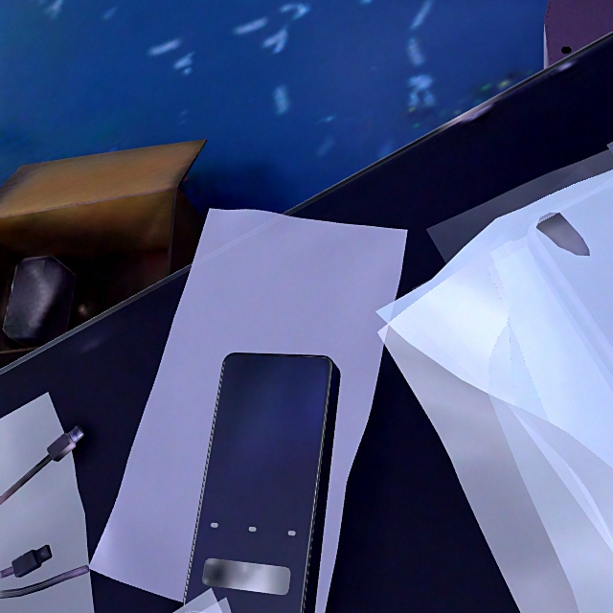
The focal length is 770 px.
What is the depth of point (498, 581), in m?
0.37
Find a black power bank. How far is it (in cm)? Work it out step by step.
Pixel: (286, 446)
Edge pixels: (204, 475), (328, 489)
Span in the image = √((328 − 204)² + (489 − 475)²) = 125 px
Physical span ≈ 6.7 cm
Depth = focal length × physical span ÷ span in the image = 770 × 6.7 ÷ 125 = 41.3 cm
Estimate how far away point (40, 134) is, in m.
1.58
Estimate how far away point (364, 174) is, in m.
0.48
